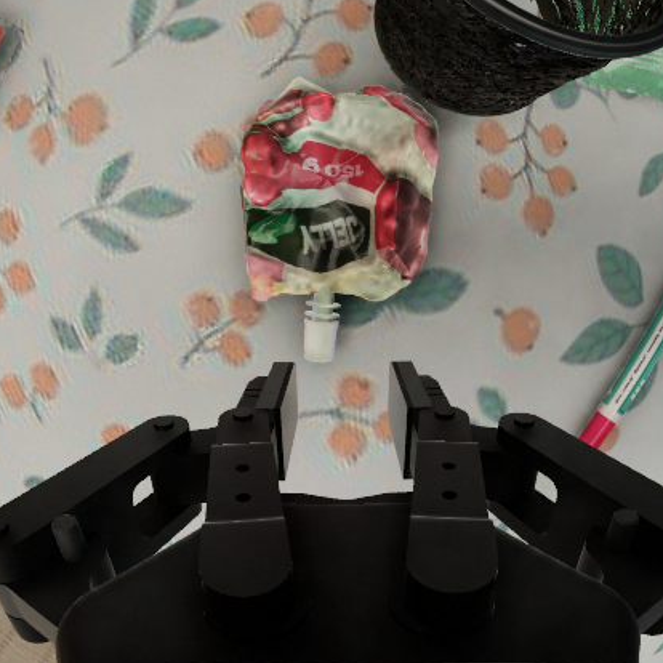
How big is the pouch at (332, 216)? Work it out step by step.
Physical size ≈ 10.7 cm
Opposite edges: (322, 321), (345, 92)
Size in pixels = √((345 − 322)² + (321 − 92)²) = 230 px
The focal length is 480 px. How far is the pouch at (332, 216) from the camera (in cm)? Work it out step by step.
Depth = focal length × physical size / size in pixels = 480 × 10.7 / 230 = 22.3 cm
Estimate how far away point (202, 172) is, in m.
0.239
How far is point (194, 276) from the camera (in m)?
0.248
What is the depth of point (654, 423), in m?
0.269
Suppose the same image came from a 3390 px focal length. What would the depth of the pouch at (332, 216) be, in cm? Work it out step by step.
Depth = focal length × physical size / size in pixels = 3390 × 10.7 / 230 = 157.7 cm
